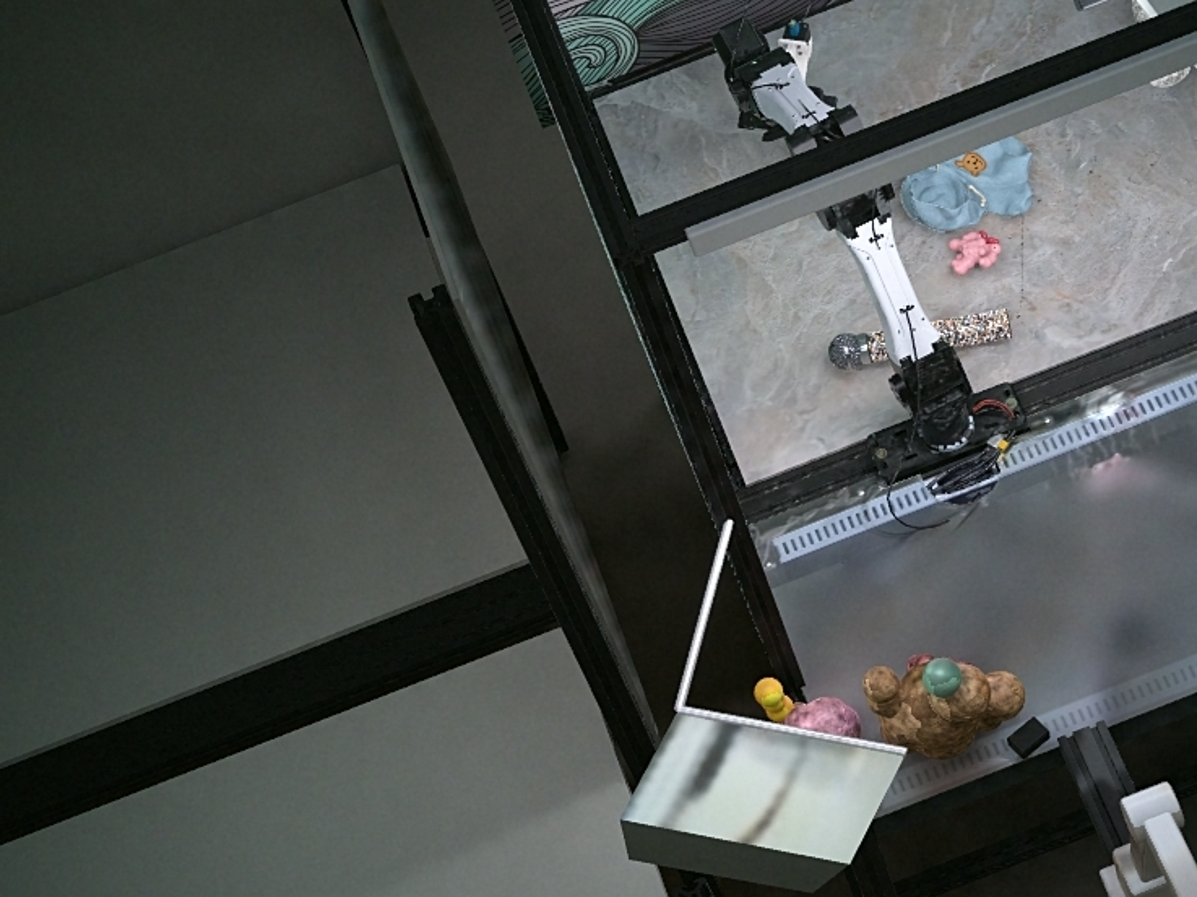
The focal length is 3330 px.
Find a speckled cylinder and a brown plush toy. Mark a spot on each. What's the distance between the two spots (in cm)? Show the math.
Speckled cylinder: pixel (963, 325), depth: about 427.8 cm
Brown plush toy: pixel (949, 719), depth: about 387.8 cm
Difference in the image plane: about 47.7 cm
Depth difference = 427.8 - 387.8 = 40.0 cm
Total distance = sqrt(difference in the image plane^2 + depth difference^2) = sqrt(47.7^2 + 40.0^2) = 62.3 cm
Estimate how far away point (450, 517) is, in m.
4.311
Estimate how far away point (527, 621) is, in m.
4.224
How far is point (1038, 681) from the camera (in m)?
4.025
